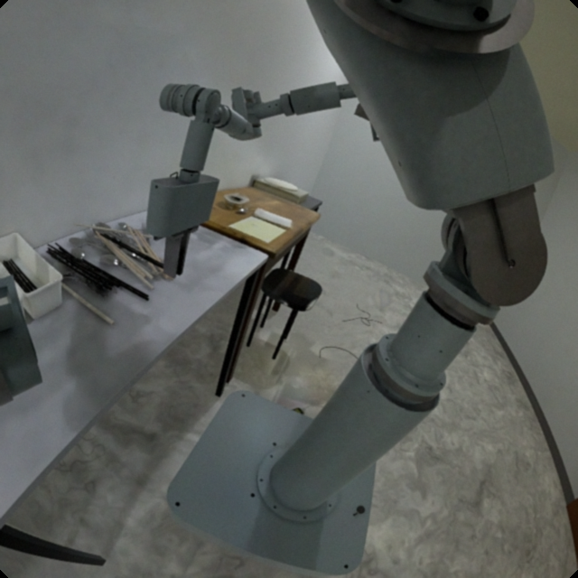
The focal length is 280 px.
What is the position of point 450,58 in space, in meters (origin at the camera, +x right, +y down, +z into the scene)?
(0.111, -0.159, 0.121)

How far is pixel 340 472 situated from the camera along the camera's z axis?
45.7 cm

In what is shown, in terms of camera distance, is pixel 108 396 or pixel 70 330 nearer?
pixel 108 396

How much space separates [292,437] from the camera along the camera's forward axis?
0.80m

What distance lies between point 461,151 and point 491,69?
0.08 metres

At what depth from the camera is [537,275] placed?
233mm

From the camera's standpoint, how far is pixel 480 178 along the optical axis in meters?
0.19

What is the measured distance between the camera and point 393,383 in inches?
14.46

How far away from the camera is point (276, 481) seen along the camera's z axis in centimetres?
59.6

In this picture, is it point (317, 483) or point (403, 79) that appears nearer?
point (403, 79)

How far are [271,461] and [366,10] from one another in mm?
900

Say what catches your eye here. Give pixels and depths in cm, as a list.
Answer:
- yellow paper sheet (265, 236): 101.7 cm
- white tray (41, 275): 41.9 cm
- dark stool (288, 285): 147.9 cm

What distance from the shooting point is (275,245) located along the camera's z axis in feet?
3.21

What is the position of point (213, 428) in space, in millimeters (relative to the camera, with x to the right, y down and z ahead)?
(-224, 415, 735)

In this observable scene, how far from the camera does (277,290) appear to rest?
140.5 cm

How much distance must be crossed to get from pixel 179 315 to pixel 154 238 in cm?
19.0

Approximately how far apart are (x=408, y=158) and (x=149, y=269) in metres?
0.61
